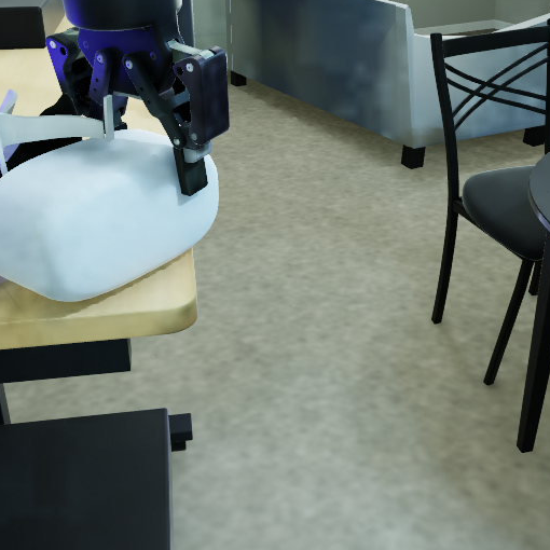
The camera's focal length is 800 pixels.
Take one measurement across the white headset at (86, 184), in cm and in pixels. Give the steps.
Physical size ≈ 14.1 cm
Edge pixels: (4, 278), (135, 129)
Apparent size = √((135 - 4)² + (278 - 129)²) = 198 px
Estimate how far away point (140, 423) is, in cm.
174.6
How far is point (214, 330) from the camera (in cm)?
250.9
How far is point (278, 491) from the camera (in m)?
1.867
